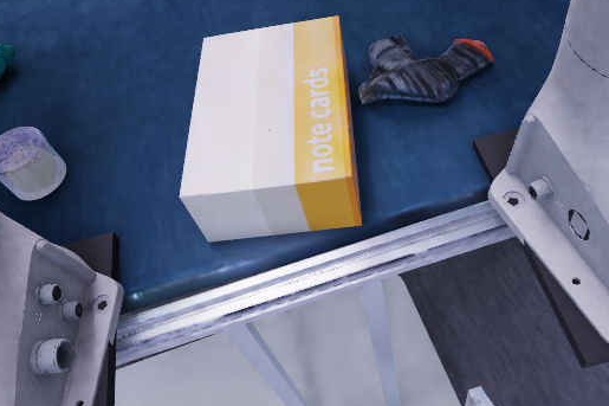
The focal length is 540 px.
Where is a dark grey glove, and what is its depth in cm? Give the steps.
Location: (432, 79)
Edge pixels: (373, 68), (484, 66)
Apparent size = sqrt((484 - 373)^2 + (68 - 66)^2) = 111 px
Real size ≈ 10.7 cm
Depth = focal length * real size / apparent size = 540 * 10.7 / 111 = 52.1 cm
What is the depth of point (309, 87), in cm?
45.9
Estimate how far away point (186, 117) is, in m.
0.569
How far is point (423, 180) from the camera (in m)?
0.468
